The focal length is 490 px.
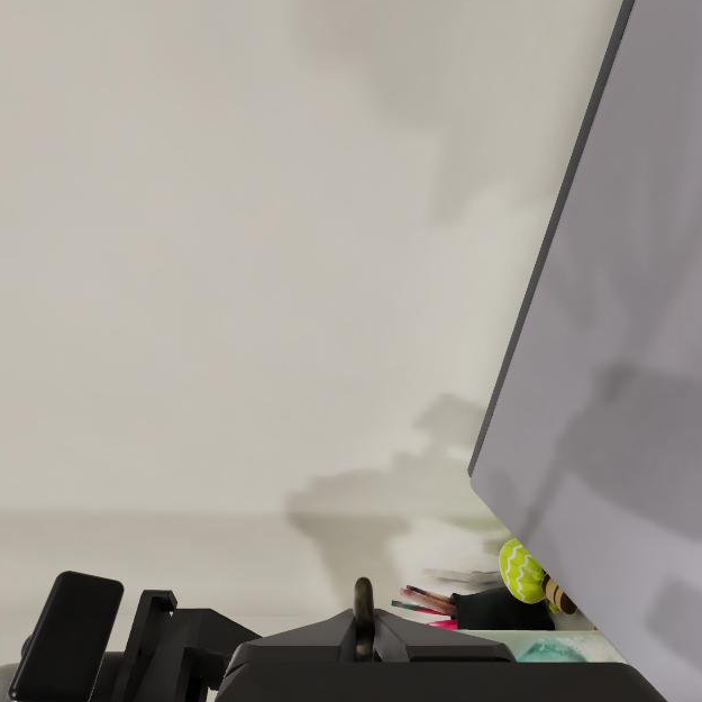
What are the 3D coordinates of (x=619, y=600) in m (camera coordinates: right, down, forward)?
(0.160, 0.150, 0.270)

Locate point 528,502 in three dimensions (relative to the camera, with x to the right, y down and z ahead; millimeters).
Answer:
(122, 107, 322)

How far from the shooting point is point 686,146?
19.8 centimetres

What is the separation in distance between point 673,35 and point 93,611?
28.9 centimetres

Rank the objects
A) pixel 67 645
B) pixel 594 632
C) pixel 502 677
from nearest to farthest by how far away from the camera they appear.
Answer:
1. pixel 502 677
2. pixel 67 645
3. pixel 594 632

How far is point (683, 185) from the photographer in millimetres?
201

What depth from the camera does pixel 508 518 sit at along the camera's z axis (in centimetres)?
34.6

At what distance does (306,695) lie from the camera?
6.8 cm

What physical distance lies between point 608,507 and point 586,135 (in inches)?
7.48

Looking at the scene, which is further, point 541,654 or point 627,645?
point 541,654

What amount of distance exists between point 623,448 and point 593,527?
0.061 metres

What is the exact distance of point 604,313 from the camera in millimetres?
242

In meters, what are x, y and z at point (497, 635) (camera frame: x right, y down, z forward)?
(0.107, 0.211, 0.329)

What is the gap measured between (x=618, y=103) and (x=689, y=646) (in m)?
0.265

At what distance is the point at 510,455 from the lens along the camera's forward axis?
328mm

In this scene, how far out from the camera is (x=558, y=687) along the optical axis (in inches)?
2.70

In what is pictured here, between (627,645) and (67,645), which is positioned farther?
(627,645)

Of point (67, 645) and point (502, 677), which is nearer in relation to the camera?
point (502, 677)

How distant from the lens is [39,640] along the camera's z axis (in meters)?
0.141

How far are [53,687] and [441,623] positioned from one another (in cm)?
45.5

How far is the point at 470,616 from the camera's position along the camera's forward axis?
0.489m

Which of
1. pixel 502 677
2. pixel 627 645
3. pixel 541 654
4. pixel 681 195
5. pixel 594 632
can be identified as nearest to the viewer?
pixel 502 677

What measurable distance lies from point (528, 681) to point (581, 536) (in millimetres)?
252
